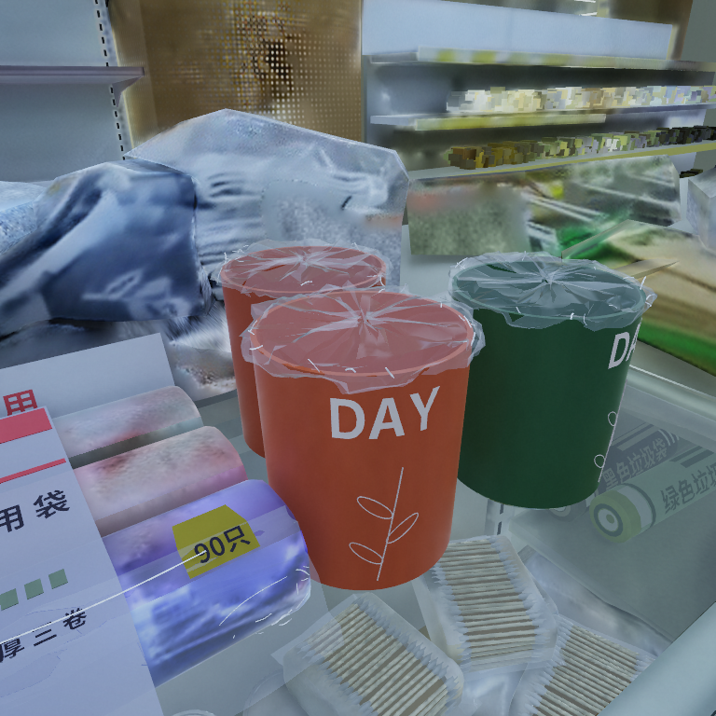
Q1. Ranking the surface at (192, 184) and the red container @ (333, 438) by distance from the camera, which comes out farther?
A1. The surface at (192, 184)

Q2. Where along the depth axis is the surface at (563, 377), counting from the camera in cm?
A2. About 21.3 centimeters

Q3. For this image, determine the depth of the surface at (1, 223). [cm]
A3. About 26.2 centimeters

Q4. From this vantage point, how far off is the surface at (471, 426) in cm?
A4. About 24.2 centimeters

